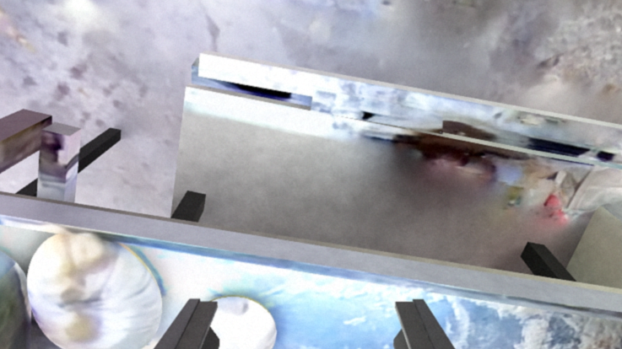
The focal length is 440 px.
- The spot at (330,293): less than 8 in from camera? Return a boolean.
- False
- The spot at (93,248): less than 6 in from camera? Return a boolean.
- False
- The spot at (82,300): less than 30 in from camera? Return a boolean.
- True
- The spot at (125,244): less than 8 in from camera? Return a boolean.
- False
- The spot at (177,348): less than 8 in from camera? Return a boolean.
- True
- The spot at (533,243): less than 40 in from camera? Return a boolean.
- True
